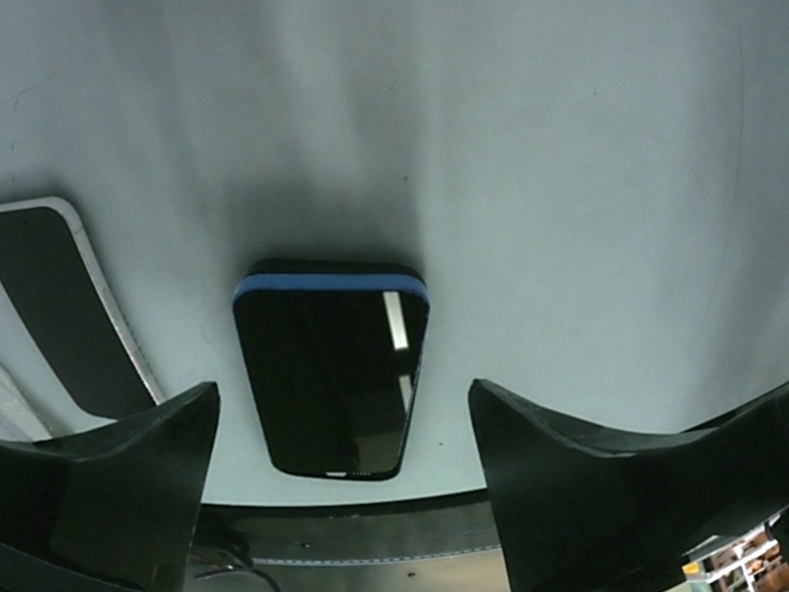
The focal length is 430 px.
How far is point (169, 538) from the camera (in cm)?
8.6
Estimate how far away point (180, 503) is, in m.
0.097
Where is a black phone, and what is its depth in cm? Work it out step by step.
Pixel: (294, 352)
Opposite edges: (246, 373), (417, 373)
Size in the image = 417 − 246 = 171 px
Physical size ≈ 7.0 cm
Distance from the camera = focal length × physical size / size in the image = 430 × 7.0 / 171 = 17.6 cm
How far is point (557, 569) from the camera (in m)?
0.065
